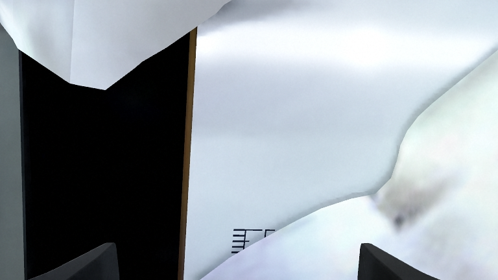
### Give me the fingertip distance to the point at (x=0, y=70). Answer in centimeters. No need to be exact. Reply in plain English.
The point at (x=0, y=70) lies roughly 43 cm from the fingertips.

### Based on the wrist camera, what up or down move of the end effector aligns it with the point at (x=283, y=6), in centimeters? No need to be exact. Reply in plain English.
Seen from the wrist camera, the point at (x=283, y=6) sits off the gripper axis vertically, at 5 cm up.

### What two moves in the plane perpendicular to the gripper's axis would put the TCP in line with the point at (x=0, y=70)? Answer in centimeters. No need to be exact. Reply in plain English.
To line the gripper up with the point at (x=0, y=70) in its own frame, it should move 22 cm left and 5 cm down.

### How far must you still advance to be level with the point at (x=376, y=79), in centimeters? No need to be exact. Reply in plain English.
Along where the gripper points, the separation between its tips and the point at (x=376, y=79) is 11 cm.

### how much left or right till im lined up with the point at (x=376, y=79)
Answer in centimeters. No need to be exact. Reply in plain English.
Relative to the jaws, the side-to-side position of the point at (x=376, y=79) is 6 cm right.

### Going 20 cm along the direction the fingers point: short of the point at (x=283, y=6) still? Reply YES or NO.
NO

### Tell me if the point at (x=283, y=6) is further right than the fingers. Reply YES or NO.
YES

